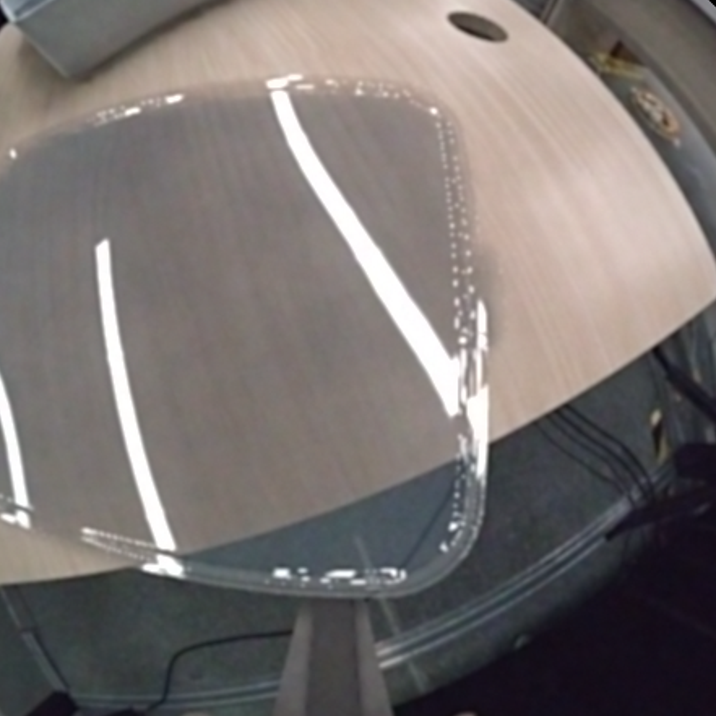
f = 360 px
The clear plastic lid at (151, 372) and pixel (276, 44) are 0.209 meters apart.
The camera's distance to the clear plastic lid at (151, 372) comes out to 0.122 meters.
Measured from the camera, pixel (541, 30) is 0.187 meters away.
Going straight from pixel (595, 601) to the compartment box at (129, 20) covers 1.336 meters.
